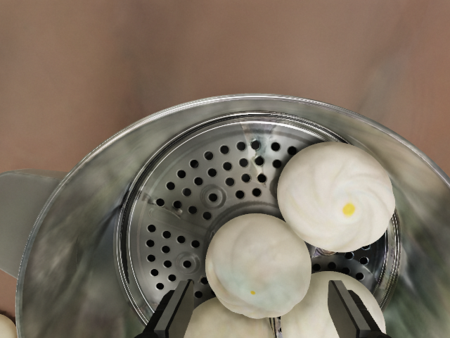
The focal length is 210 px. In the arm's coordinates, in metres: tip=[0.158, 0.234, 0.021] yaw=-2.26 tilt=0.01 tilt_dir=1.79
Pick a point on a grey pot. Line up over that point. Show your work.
Grey pot: pixel (137, 184)
Where the gripper would land: (260, 252)
Error right in the picture: about -0.099 m
Error up in the picture: about 0.059 m
Picture right, in the arm's axes = (cos(yaw), sin(yaw)) = (cos(-2.26), sin(-2.26)) = (-0.636, -0.772)
Picture up, in the arm's axes = (-sin(yaw), cos(yaw)) = (0.772, -0.636)
Move = error right * picture right + error up * picture up = -0.099 * (-0.636, -0.772) + 0.059 * (0.772, -0.636) = (0.109, 0.039) m
Target = tip + move = (0.158, 0.234) + (0.109, 0.039) = (0.267, 0.273) m
Length of the move = sqrt(0.109^2 + 0.039^2) = 0.116 m
Lined up already (within 0.02 m)? 0.116 >= 0.02, so no
